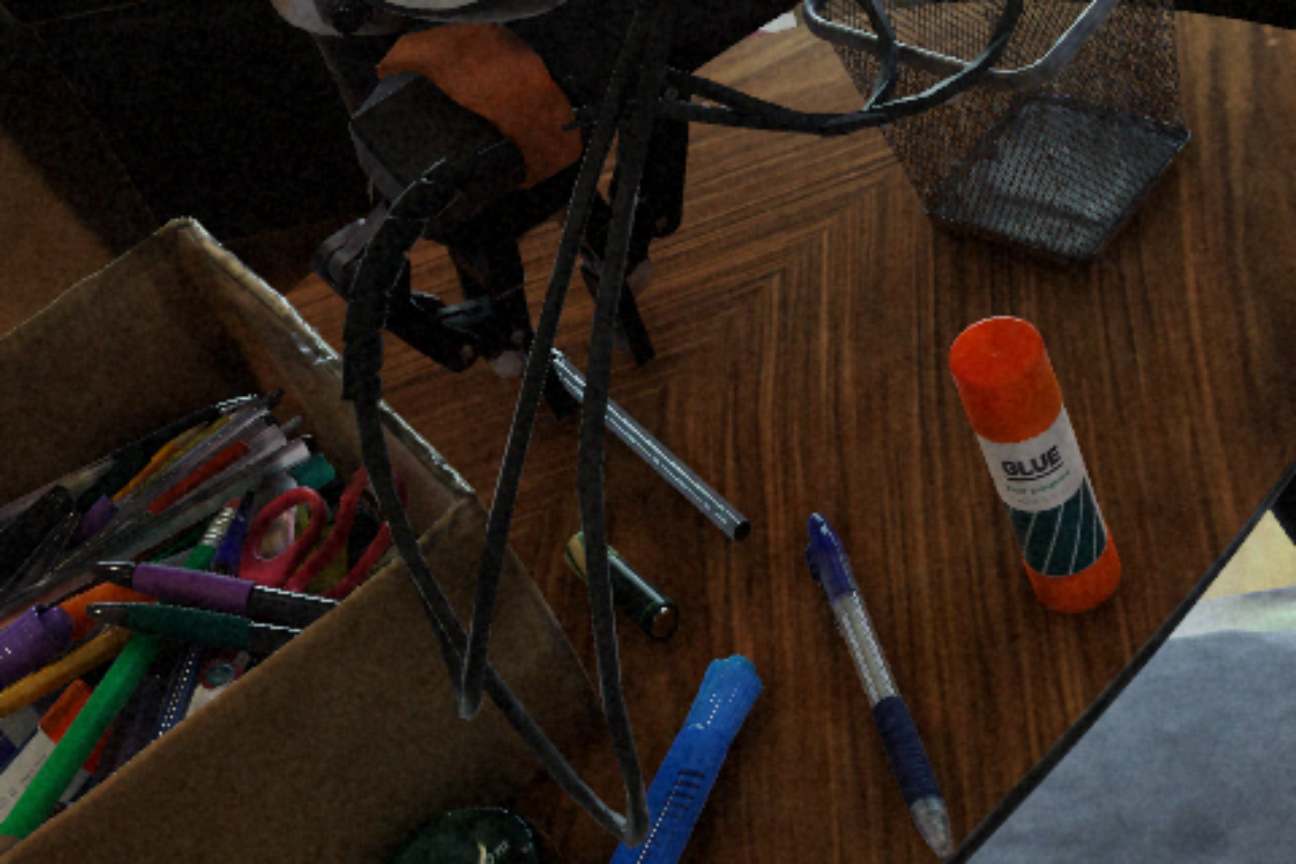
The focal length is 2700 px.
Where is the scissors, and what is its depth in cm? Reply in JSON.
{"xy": [279, 565], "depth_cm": 84.9}
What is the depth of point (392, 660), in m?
0.778
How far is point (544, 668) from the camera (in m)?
0.811
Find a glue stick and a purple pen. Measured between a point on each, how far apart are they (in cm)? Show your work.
Glue stick: at (1065, 538), depth ≈ 79.3 cm
Purple pen: at (306, 608), depth ≈ 82.6 cm
Offset across the image ≈ 23.1 cm
Depth offset = 82.6 − 79.3 = 3.3 cm
Distance = √(offset across the image² + depth offset²) = √(23.1² + 3.3²) = 23.3 cm
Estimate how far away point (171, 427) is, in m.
0.923
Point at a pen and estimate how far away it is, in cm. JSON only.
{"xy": [646, 441], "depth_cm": 90.9}
